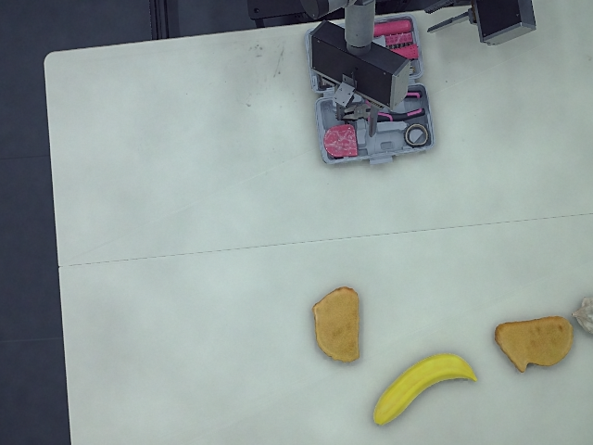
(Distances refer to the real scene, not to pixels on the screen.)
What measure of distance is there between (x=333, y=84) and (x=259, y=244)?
0.310m

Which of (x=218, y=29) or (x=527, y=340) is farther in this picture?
(x=218, y=29)

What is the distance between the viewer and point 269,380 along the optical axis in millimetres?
1428

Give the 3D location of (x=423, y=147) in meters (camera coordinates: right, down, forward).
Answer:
(0.221, -0.130, 1.443)

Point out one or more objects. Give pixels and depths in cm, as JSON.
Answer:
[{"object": "yellow banana", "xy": [432, 366], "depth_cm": 138.2}, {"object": "pink tape measure", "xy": [337, 134], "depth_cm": 145.2}, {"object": "pink screwdriver", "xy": [392, 29], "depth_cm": 146.7}, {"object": "brown bread slice", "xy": [329, 328], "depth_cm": 141.1}]

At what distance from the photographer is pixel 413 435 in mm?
1404

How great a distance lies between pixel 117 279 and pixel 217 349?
21.8 cm

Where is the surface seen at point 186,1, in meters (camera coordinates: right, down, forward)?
(-0.303, -0.610, 2.281)

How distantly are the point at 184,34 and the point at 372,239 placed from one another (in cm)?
107.9

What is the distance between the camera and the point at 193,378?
143.5cm

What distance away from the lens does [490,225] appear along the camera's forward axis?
1440 millimetres

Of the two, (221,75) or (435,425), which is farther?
(221,75)

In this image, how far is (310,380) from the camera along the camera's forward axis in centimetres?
142.4

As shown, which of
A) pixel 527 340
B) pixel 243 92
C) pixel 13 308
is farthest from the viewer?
pixel 13 308

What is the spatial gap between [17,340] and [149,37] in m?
0.895

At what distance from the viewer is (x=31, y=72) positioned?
2279mm

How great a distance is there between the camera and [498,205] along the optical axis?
144.4 cm

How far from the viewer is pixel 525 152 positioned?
57.18 inches
